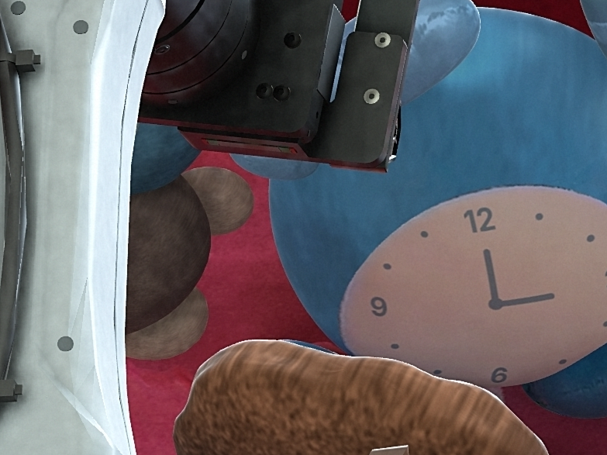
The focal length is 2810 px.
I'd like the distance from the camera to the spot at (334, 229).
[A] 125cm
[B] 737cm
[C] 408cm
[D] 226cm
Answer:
A
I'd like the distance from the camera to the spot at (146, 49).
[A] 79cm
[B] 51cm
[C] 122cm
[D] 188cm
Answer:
A
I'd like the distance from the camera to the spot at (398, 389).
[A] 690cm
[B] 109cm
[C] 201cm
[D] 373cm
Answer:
B
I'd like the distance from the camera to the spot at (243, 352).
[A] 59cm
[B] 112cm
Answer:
B
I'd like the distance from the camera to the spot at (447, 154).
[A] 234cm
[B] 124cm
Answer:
B
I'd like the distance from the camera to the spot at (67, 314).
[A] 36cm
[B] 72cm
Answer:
B
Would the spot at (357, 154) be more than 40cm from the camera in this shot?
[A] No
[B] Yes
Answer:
B
